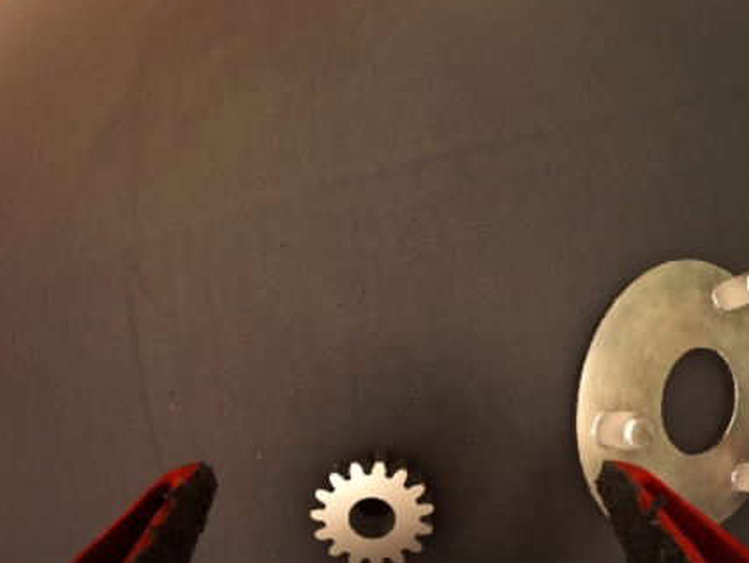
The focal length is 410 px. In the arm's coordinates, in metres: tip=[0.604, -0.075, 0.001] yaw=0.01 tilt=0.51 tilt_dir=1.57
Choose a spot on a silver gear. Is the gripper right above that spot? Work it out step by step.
Silver gear: at (407, 528)
Where the gripper would land: (402, 454)
Error right in the image ≈ 0.001 m
Error up in the image ≈ -0.023 m
Image right, in the arm's axes = (cos(yaw), sin(yaw)) = (cos(0.01), sin(0.01)) = (1.000, 0.010)
Image up, in the arm's axes = (-sin(yaw), cos(yaw)) = (-0.010, 1.000)
Move = error right × image right + error up × image up = 0.001 × (1.000, 0.010) + (-0.023) × (-0.010, 1.000) = (0.001, -0.023) m
Goal = tip + move = (0.604, -0.075) + (0.001, -0.023) = (0.605, -0.098) m
Distance to move = √(0.001² + (-0.023)²) = 0.023 m
Lined up (within 0.02 m)? 0.023 ≥ 0.02, so no
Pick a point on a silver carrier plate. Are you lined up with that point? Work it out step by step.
Silver carrier plate: at (621, 362)
Where the gripper would land: (402, 454)
Error right in the image ≈ 0.092 m
Error up in the image ≈ 0.030 m
Image right, in the arm's axes = (cos(yaw), sin(yaw)) = (cos(0.01), sin(0.01)) = (1.000, 0.010)
Image up, in the arm's axes = (-sin(yaw), cos(yaw)) = (-0.010, 1.000)
Move = error right × image right + error up × image up = 0.092 × (1.000, 0.010) + 0.030 × (-0.010, 1.000) = (0.092, 0.031) m
Goal = tip + move = (0.604, -0.075) + (0.092, 0.031) = (0.696, -0.044) m
Distance to move = √(0.092² + 0.031²) = 0.097 m
Lined up (within 0.02 m)? 0.097 ≥ 0.02, so no
